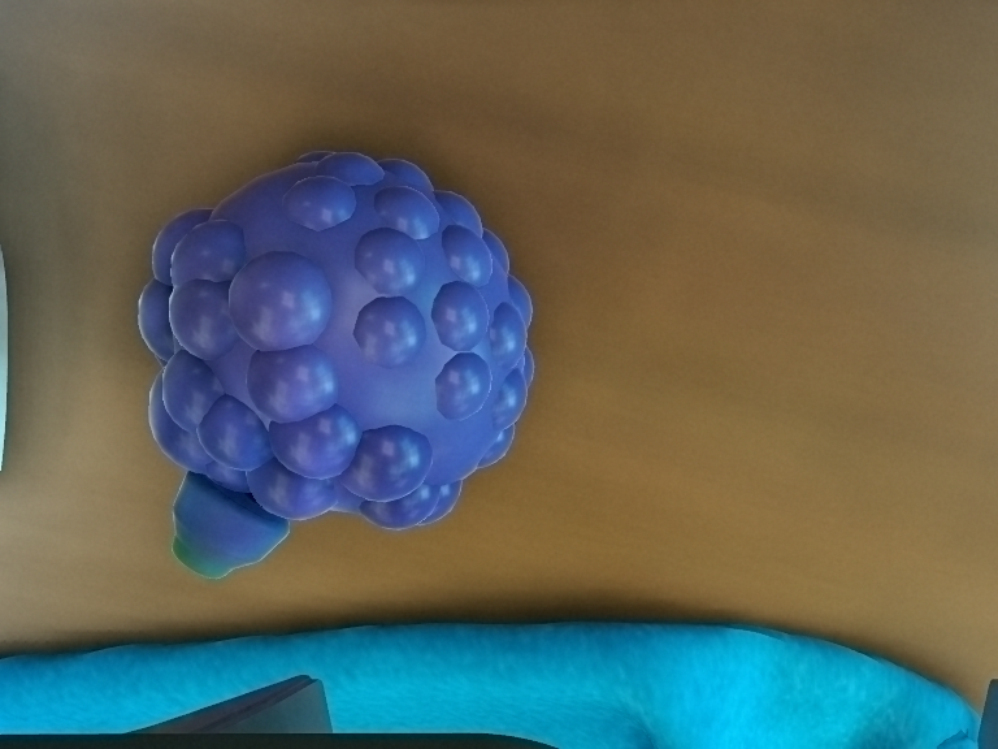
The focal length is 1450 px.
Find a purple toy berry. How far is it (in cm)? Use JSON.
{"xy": [321, 281], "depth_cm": 19.1}
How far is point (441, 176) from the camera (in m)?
0.23
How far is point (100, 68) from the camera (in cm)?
22.0
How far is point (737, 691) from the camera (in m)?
0.26
